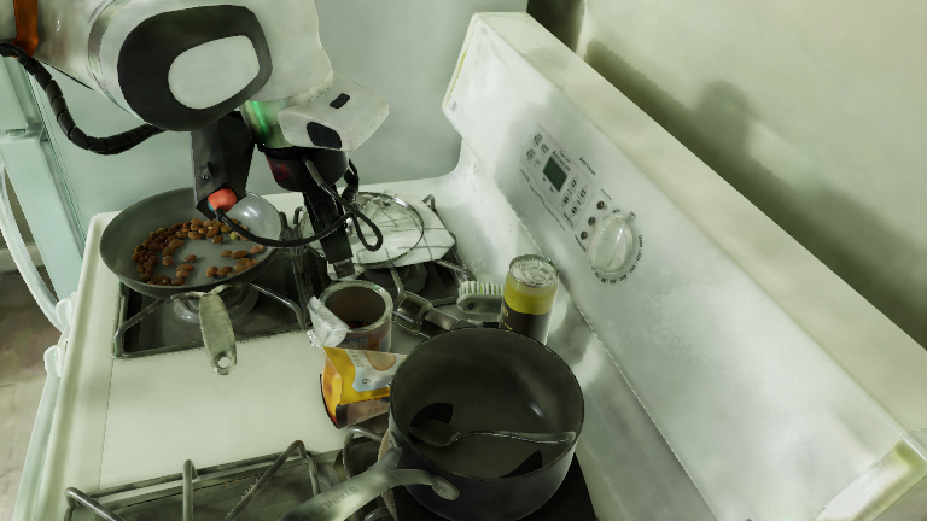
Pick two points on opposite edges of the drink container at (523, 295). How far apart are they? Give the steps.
Real size ≈ 5.5 cm
Edge pixels: (503, 291), (555, 302)
Size in pixels = √((555 - 503)² + (302 - 291)²) = 53 px
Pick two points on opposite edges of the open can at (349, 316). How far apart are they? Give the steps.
Real size ≈ 9.0 cm
Edge pixels: (311, 319), (391, 314)
Size in pixels = √((391 - 311)² + (319 - 314)²) = 80 px
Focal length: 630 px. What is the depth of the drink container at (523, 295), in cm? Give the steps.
Distance from the camera = focal length × real size / size in pixels = 630 × 5.5 / 53 = 65.4 cm
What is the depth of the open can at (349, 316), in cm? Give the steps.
Distance from the camera = focal length × real size / size in pixels = 630 × 9.0 / 80 = 70.9 cm
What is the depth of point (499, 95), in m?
0.819
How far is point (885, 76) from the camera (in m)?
0.567
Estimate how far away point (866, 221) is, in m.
0.606
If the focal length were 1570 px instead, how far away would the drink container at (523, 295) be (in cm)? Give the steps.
Distance from the camera = focal length × real size / size in pixels = 1570 × 5.5 / 53 = 162.9 cm
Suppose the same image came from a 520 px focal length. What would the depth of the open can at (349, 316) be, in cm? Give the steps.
Distance from the camera = focal length × real size / size in pixels = 520 × 9.0 / 80 = 58.5 cm
